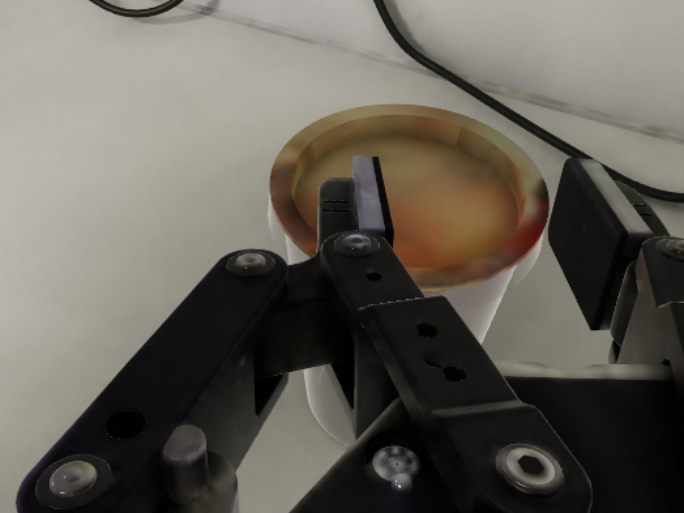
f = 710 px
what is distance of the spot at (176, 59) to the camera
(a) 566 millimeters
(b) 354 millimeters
a

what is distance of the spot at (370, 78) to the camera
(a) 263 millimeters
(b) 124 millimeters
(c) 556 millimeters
c

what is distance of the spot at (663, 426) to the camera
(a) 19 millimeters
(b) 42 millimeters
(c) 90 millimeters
c

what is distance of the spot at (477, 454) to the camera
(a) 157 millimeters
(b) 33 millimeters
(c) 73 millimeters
c

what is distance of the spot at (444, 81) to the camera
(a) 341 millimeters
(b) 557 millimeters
b

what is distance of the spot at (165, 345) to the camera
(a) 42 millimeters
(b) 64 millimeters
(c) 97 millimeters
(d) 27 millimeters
c

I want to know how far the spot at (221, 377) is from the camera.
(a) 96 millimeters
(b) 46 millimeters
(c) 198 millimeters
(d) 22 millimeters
a

